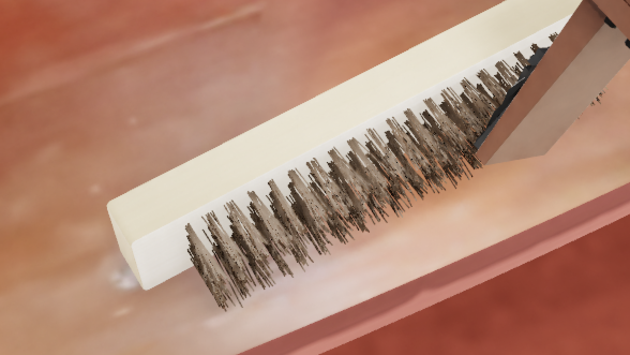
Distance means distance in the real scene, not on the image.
Straight-line distance, pixel 210,225 to pixel 297,259: 28 mm.
Straight-line distance, pixel 354,169 to the light wooden wire brush near 319,150: 19 mm.
Straight-line distance, pixel 392,116 to pixel 306,114: 25 mm.
Straight-line distance, pixel 214,266 to pixel 612,32: 123 mm.
The distance between the lens and the light wooden wire brush near 319,150 is 372 mm.
Between pixel 612,32 and pixel 392,116, the one that lies farther from the camera is pixel 392,116.
Looking through the camera, pixel 210,225 is about 370 mm away.
Pixel 306,114 has a depth from the camera of 376 mm.
